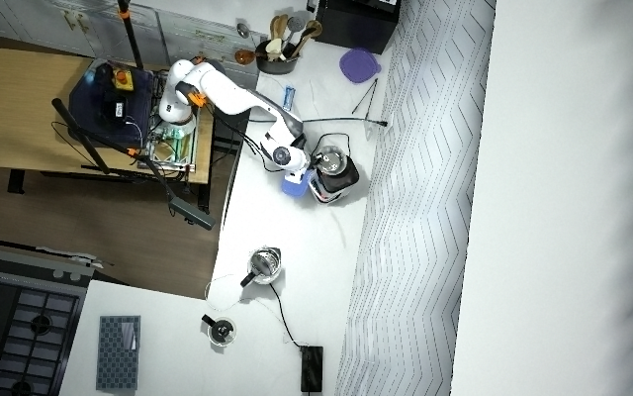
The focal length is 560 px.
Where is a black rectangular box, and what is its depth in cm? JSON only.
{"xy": [309, 353], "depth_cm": 246.0}
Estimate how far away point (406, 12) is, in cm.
273.5
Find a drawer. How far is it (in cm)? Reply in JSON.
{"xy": [188, 27], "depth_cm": 292.3}
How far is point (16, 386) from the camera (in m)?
2.290
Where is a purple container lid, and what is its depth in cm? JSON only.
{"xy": [355, 66], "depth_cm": 278.0}
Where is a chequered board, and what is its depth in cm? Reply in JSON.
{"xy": [121, 368], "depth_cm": 233.8}
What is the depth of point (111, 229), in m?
3.389
